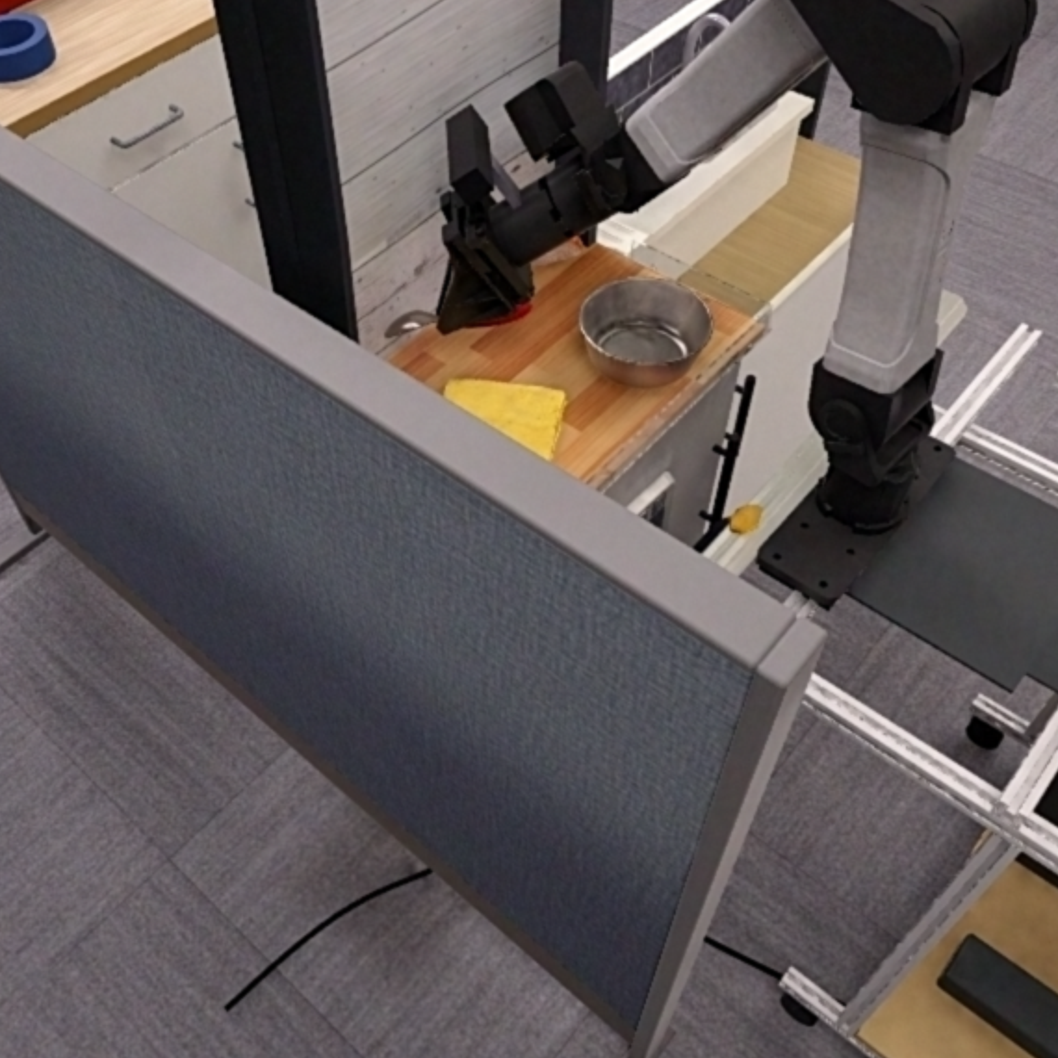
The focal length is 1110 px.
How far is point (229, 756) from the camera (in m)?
1.470
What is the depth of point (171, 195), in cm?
160.6
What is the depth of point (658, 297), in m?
1.052
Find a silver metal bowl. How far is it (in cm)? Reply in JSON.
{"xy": [617, 329], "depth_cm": 106.7}
